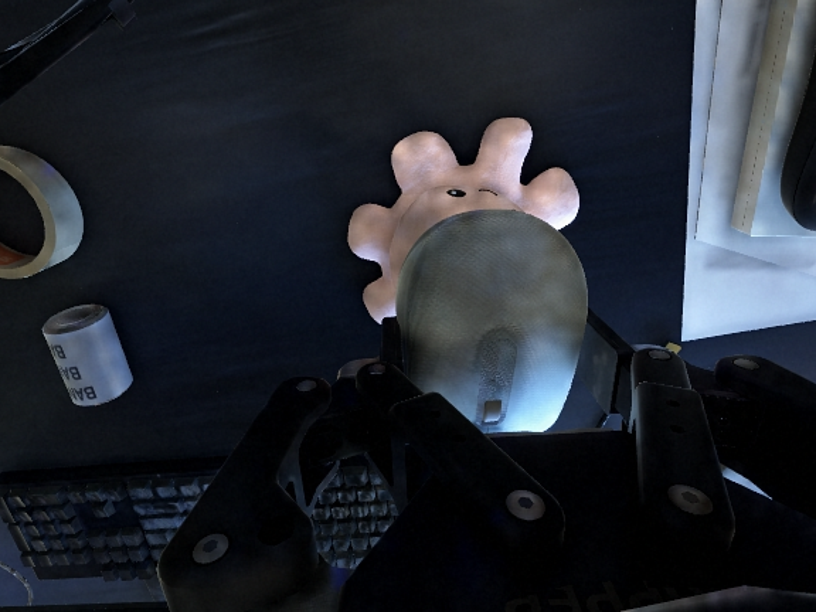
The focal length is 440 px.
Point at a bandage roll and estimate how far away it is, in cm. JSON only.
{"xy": [84, 354], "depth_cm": 35.2}
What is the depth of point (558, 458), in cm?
8.7
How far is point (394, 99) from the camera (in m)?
0.308
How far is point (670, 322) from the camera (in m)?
0.373
